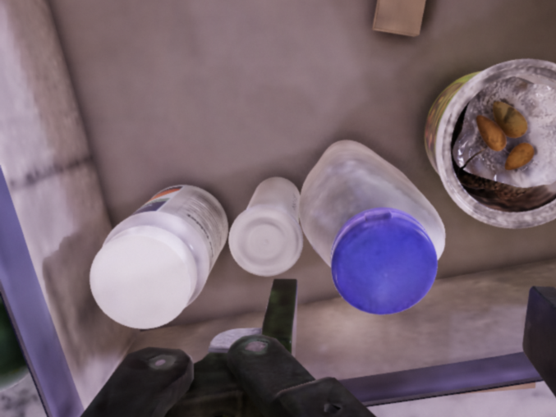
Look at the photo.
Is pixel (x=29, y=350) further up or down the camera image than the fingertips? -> down
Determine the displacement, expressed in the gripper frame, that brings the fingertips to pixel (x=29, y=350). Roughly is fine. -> left 6 in, down 2 in, forward 2 in
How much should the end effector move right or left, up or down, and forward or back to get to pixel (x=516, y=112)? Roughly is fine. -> right 3 in, up 2 in, forward 5 in
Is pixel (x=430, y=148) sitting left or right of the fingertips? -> right
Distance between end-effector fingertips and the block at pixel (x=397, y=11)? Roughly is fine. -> roughly 7 in
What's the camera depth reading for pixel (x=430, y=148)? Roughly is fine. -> roughly 12 in
